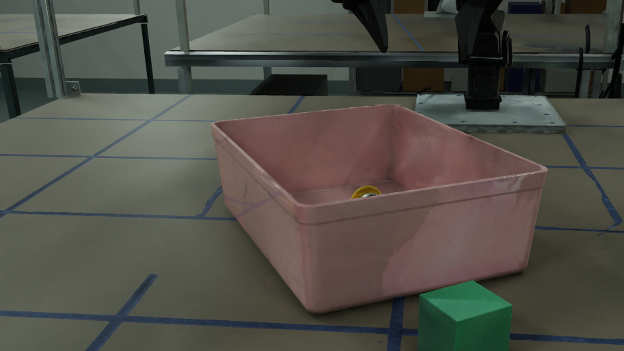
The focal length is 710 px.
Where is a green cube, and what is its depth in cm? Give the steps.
Position in the image: (478, 330)
Edge pixels: (418, 329), (509, 331)
Size in pixels = √((509 - 418)² + (331 - 329)²) = 91 px
Physical size ≈ 6.8 cm
Distance = focal length × physical size / size in pixels = 710 × 6.8 / 91 = 53.1 cm
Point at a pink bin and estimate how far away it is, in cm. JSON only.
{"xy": [306, 187], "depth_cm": 89.3}
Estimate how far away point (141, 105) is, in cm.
140.9
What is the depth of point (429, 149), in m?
0.833
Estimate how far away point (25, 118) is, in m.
1.314
